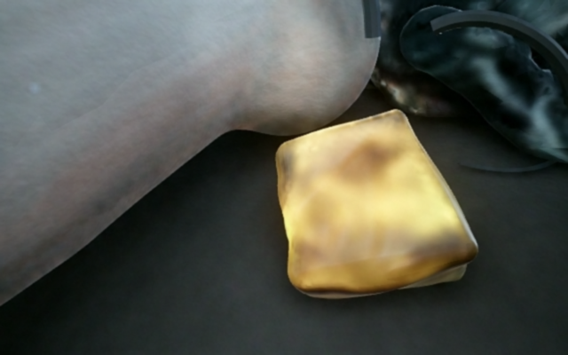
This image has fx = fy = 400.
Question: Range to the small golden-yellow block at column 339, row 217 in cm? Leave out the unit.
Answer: 11.6

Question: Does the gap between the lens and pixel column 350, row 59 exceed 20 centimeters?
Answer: No

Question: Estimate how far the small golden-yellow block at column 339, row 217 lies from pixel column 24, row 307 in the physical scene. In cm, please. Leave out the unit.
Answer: 12.3

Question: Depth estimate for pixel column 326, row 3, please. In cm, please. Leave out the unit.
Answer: 14.4

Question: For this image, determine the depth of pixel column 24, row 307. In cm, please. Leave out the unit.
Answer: 14.8

